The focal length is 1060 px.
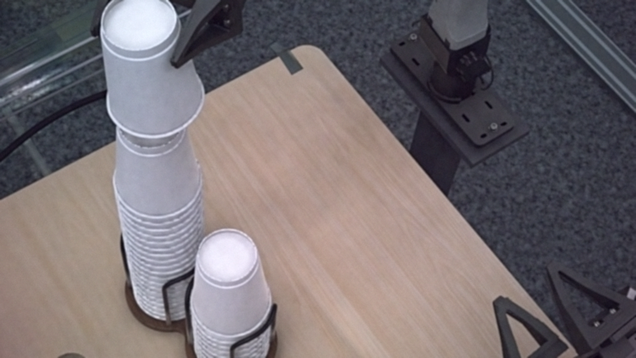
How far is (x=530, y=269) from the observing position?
214.8cm

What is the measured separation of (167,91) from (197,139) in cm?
54.3

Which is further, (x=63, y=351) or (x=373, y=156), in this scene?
(x=373, y=156)

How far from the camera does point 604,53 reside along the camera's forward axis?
2.416m

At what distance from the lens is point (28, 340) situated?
124.9 centimetres

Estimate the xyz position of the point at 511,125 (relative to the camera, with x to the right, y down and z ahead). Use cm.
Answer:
(25.8, -7.2, 141.2)

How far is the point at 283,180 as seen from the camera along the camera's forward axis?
1.383m

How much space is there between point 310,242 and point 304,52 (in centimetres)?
30.0

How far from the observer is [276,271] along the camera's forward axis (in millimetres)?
1316

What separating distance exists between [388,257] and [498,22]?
126.8 cm

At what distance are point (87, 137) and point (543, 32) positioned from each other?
1.071m

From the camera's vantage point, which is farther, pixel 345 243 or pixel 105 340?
pixel 345 243

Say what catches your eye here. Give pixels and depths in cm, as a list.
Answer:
- double cup holder [181, 324]: 125.9 cm
- white paper cup [222, 286]: 104.7 cm

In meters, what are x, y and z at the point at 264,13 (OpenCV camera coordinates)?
(-0.122, -0.380, 2.436)

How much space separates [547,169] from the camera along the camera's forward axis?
7.454 feet

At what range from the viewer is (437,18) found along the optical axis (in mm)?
1288

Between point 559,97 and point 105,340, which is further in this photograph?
point 559,97

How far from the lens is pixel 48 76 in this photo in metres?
2.309
